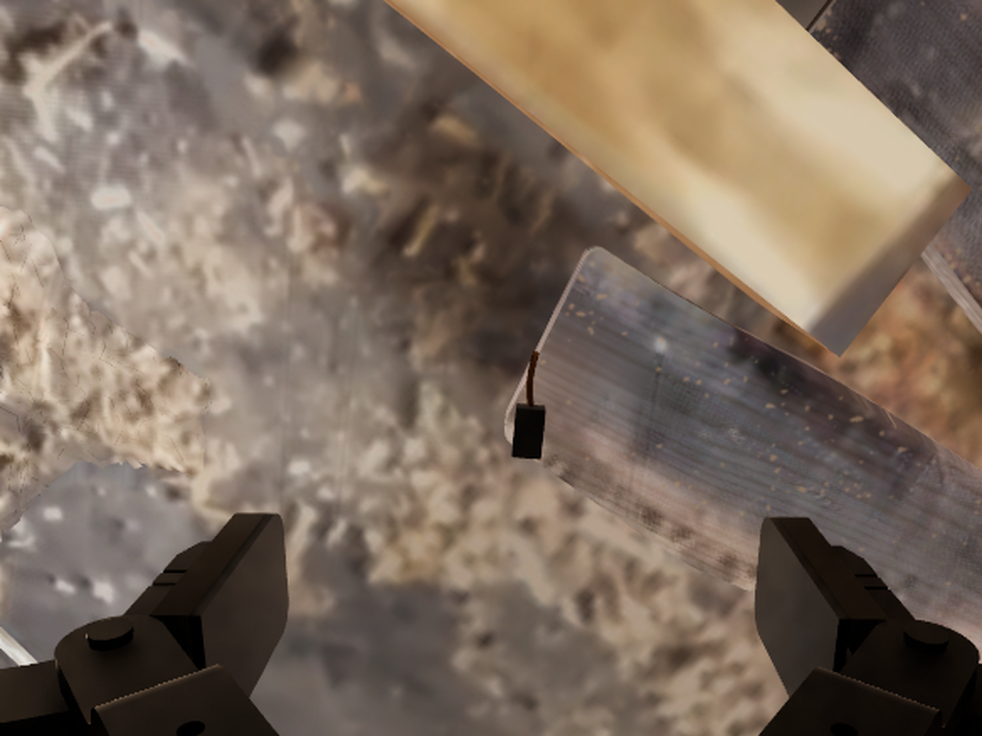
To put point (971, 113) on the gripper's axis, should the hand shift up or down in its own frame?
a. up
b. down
a
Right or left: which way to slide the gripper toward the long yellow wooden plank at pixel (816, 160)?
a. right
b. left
a
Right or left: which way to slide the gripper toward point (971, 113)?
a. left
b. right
b
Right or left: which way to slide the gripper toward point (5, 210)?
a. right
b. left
b
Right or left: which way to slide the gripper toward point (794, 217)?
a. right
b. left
a
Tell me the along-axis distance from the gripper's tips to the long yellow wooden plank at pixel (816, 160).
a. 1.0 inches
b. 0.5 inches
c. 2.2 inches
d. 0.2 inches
a
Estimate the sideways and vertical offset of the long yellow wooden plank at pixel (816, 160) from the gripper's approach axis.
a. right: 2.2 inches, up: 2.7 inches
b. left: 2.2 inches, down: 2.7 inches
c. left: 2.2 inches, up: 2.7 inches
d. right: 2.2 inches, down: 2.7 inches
a
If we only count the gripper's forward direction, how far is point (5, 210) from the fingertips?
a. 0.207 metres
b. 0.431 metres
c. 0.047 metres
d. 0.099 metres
d
